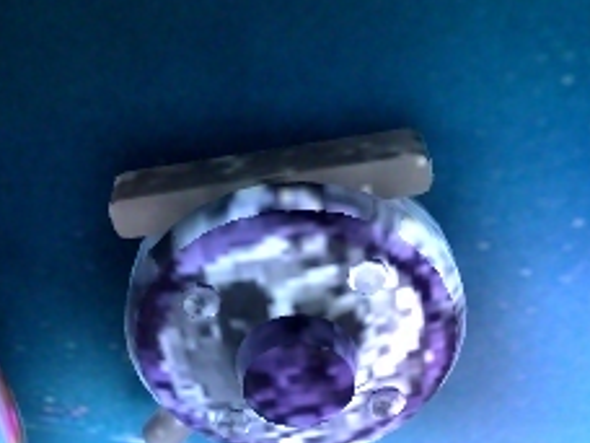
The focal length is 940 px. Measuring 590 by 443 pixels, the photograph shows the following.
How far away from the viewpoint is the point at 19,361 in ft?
0.52

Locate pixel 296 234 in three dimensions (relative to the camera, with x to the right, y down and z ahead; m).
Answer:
(0.000, 0.002, 0.129)

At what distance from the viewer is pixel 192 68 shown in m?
0.13

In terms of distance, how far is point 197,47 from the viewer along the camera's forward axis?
0.423ft

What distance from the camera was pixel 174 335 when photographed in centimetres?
13.7

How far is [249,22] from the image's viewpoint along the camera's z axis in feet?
0.42

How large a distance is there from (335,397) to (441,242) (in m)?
0.03

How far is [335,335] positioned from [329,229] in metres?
0.01

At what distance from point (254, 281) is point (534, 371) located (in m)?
0.06

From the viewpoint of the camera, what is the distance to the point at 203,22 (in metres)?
0.13

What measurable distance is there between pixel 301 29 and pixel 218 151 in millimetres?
22

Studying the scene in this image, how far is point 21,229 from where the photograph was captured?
0.14 m

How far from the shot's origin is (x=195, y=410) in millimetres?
146

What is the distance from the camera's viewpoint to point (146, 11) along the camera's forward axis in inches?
4.95

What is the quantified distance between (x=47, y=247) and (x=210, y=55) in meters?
0.04

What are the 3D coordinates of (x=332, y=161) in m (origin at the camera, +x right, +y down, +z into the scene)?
(0.005, -0.008, 0.130)

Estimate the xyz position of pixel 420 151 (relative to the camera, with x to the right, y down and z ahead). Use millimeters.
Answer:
(17, -10, 130)

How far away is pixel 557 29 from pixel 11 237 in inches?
3.41
